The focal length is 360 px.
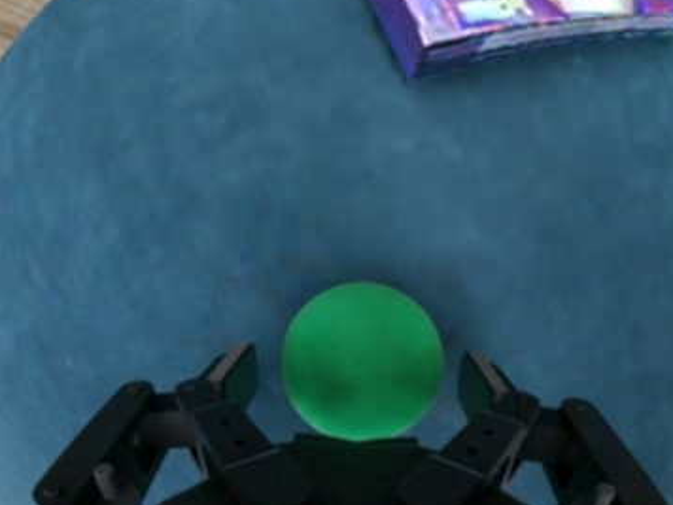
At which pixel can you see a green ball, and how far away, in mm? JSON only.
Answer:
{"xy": [343, 369], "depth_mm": 108}

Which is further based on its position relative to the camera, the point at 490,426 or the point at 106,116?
the point at 106,116

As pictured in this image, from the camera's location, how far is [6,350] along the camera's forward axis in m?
0.190

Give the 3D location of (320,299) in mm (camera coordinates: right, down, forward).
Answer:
(-6, 17, 130)

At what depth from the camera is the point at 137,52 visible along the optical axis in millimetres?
154

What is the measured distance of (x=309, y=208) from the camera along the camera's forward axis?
6.37 inches

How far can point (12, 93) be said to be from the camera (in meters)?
0.161

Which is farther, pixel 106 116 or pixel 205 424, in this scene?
pixel 106 116

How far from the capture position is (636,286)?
0.510 feet

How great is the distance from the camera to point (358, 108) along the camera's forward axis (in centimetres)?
15.3

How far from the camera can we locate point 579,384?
0.545 ft

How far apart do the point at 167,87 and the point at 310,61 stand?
0.237 feet

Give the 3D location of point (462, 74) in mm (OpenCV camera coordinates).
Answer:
(56, -83, 147)

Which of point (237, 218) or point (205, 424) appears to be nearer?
point (205, 424)

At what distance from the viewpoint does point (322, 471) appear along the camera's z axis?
0.067 metres

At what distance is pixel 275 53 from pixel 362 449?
0.161 meters

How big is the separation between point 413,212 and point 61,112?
0.207 meters

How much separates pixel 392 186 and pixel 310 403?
9.7 cm
